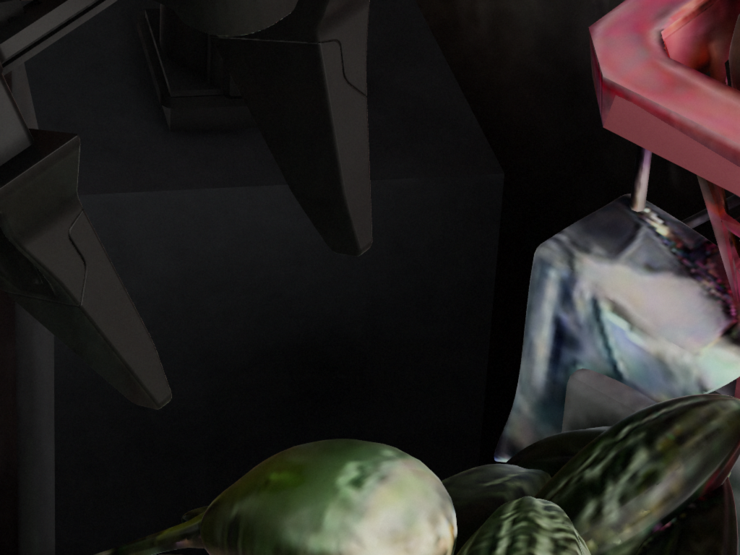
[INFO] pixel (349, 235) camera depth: 0.58m
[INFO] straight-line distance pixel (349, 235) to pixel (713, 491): 0.12m
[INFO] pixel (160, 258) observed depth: 0.84m
